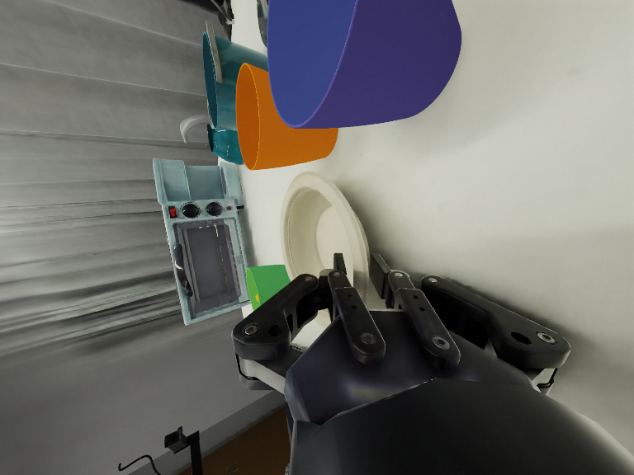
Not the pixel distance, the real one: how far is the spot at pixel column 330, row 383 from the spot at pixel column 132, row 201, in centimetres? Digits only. 183.4
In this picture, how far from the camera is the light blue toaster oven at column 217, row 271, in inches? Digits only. 21.2
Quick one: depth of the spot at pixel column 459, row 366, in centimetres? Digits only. 6.7
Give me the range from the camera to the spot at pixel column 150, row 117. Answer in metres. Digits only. 0.848
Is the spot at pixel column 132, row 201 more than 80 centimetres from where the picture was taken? Yes
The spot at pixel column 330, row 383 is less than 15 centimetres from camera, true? Yes
